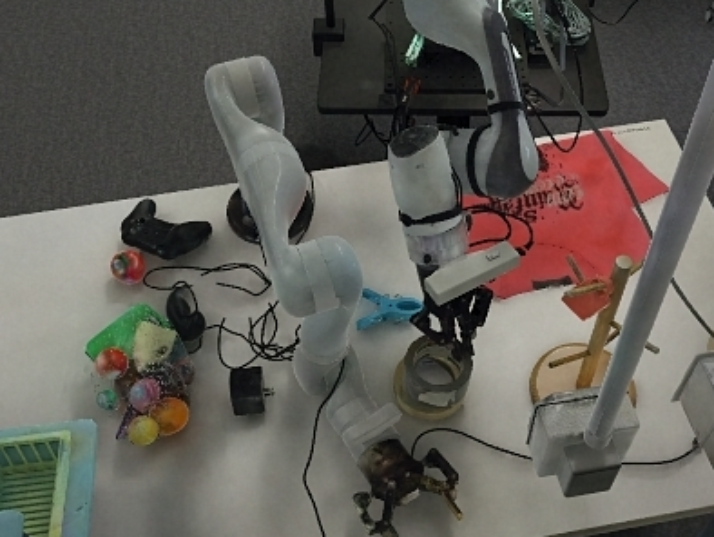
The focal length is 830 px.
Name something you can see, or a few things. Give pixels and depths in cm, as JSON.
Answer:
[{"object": "black game controller", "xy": [156, 244], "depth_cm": 147.6}, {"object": "black power adapter", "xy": [252, 387], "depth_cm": 129.2}, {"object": "blue plastic clamp", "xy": [392, 305], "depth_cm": 140.3}]

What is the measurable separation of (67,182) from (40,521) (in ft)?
5.396

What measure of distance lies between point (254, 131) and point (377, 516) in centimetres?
58.4

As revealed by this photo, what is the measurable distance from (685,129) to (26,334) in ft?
6.874

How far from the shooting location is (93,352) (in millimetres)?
1319

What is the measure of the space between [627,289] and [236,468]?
72.0 cm

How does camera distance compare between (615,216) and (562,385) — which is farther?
(615,216)

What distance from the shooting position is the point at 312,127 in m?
2.723

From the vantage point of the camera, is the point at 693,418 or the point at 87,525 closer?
the point at 693,418

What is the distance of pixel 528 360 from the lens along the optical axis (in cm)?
135.5

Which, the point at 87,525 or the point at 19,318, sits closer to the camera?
the point at 87,525

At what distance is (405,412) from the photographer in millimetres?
1313

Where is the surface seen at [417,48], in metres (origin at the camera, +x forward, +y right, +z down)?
(1.737, 0.129, -0.466)

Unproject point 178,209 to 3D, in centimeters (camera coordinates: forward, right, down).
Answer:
(158.1, -33.9, -11.3)

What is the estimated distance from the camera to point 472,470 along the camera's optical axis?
125.2 cm

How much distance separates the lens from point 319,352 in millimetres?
1192

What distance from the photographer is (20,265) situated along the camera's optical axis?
4.996ft

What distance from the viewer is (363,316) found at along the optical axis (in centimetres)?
142.0
